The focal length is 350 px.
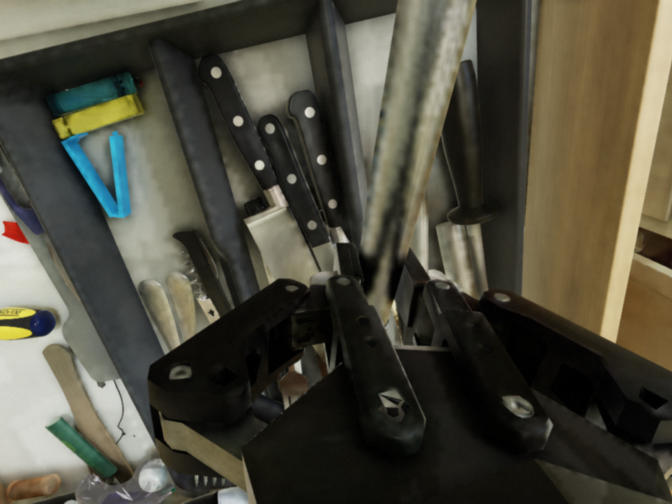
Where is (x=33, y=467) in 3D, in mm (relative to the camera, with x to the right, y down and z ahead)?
(-365, 260, 395)

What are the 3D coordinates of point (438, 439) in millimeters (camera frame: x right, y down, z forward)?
(20, 37, 72)

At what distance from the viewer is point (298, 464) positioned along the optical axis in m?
0.065

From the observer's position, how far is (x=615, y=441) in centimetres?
7.9

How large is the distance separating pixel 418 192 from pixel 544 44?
0.696 feet

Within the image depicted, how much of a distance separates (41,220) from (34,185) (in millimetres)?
25

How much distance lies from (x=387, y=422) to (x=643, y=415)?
0.197 feet

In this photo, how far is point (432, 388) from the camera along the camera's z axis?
0.279ft

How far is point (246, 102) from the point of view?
25.5cm

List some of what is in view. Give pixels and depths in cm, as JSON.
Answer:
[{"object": "sharpening steel", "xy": [458, 117], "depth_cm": 24.5}, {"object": "chef knife", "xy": [275, 248], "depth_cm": 28.4}]

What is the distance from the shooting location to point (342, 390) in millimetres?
82

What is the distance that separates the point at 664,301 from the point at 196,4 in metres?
0.927

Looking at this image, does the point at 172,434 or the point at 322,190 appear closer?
the point at 172,434

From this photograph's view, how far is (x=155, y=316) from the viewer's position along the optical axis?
0.314 m

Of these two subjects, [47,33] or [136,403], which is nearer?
[47,33]

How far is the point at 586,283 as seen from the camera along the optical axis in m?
0.252

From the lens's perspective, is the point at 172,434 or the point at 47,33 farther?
the point at 47,33

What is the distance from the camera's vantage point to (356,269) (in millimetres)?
140
